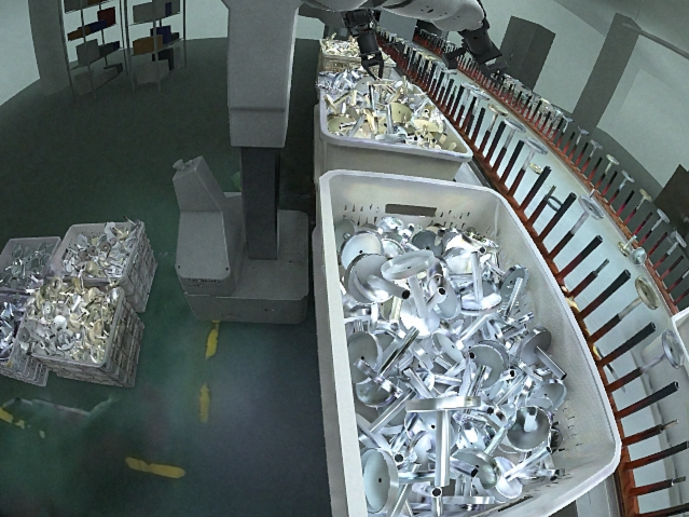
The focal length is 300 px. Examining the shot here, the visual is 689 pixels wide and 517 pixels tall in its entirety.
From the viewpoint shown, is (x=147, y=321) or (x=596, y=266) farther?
(x=147, y=321)

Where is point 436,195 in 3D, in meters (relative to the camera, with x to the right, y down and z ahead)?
(0.166, -0.113, 0.526)

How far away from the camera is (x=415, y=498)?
0.28m

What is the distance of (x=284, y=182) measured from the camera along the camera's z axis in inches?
77.31

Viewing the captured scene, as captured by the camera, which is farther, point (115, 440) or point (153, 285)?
point (153, 285)

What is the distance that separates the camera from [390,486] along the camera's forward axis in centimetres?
19.7

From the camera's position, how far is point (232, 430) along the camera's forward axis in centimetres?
96.9

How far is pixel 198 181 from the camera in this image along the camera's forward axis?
0.90 metres

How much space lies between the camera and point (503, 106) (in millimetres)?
1499

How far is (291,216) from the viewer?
1.39 metres

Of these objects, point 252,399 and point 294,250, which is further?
point 294,250

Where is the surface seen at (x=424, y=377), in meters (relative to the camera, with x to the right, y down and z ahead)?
(0.102, 0.152, 0.361)

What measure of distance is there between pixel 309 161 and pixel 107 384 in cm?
192.5

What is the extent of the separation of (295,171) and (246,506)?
1974 millimetres

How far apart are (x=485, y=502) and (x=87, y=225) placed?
1723 millimetres

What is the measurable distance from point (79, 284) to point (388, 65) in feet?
5.33

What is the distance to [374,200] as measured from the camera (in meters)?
0.52
